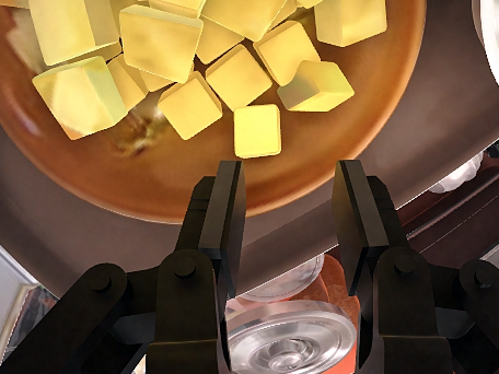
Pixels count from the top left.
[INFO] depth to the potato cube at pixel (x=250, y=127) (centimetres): 13.2
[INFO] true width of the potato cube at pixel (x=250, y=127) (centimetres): 1.8
